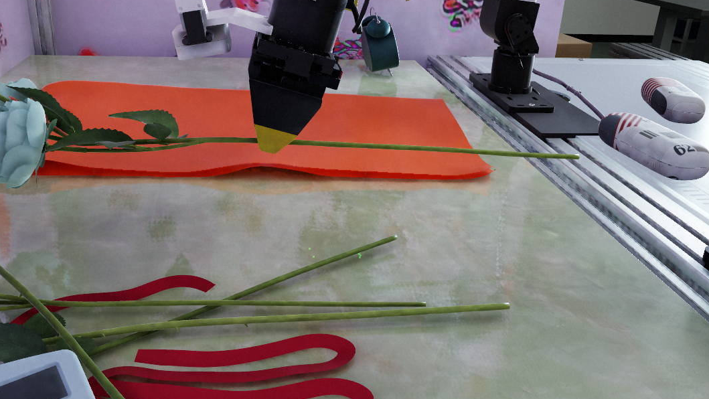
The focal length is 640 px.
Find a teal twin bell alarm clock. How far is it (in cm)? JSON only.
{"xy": [377, 36], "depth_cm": 107.6}
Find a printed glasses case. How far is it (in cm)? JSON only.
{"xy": [617, 133], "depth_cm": 78.8}
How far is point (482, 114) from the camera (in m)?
1.00
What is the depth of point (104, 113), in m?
0.80
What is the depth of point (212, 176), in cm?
67.5
